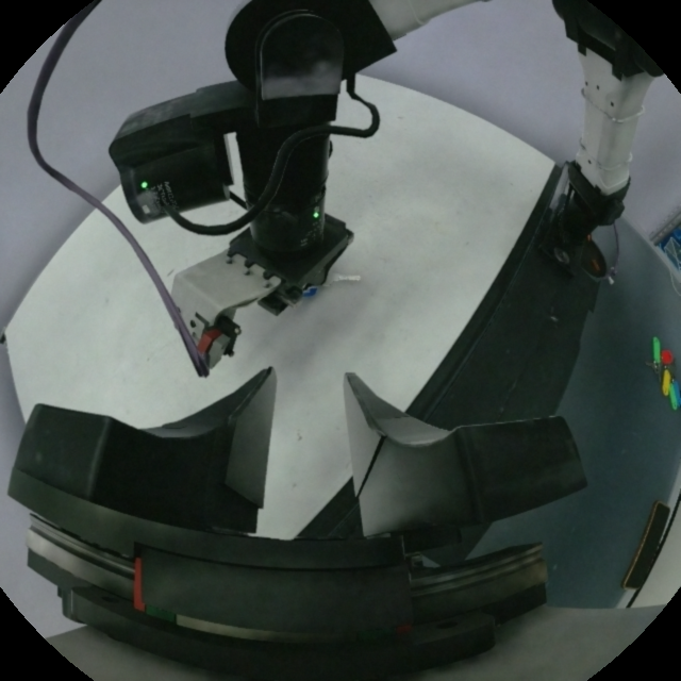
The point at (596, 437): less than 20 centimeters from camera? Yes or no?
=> No
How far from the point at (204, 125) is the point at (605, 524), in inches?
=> Approximately 22.1 inches
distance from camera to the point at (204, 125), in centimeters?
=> Approximately 9.9 centimeters
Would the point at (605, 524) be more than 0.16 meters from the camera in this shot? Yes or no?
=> Yes
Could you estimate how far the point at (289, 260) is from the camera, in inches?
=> Approximately 8.1 inches
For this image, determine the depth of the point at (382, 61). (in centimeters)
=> Approximately 53.5 centimeters
